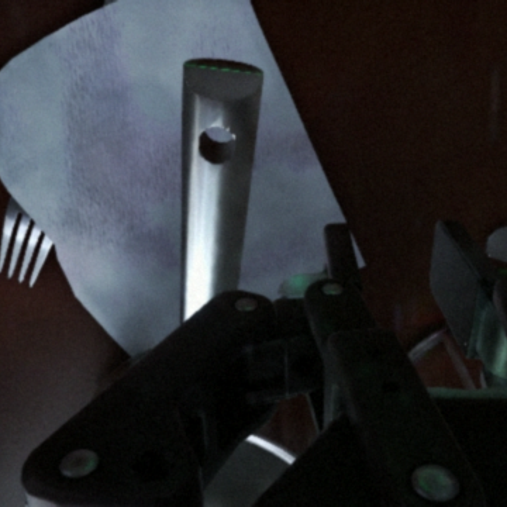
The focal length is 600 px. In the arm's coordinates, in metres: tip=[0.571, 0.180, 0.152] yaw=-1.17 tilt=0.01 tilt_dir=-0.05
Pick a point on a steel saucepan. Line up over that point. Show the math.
Steel saucepan: at (227, 186)
Spot straight below the gripper: (340, 136)
Offset right in the image ≈ -0.046 m
Offset up in the image ≈ 0.011 m (measured in the arm's xy plane; from this camera angle, the point appears below the landing spot)
Image right, in the arm's axes = (cos(yaw), sin(yaw)) = (cos(-1.17), sin(-1.17)) = (0.390, -0.921)
Image up, in the arm's axes = (-sin(yaw), cos(yaw)) = (0.921, 0.390)
Move = offset right · image right + offset up · image up = -0.046 · (0.390, -0.921) + 0.011 · (0.921, 0.390) = (-0.008, 0.047) m
Target = tip + move = (0.571, 0.180) + (-0.008, 0.047) = (0.563, 0.227) m
Length of the move = √((-0.008)² + 0.047²) = 0.048 m
Lined up before the move (within 0.02 m)? 0.048 ≥ 0.02, so no
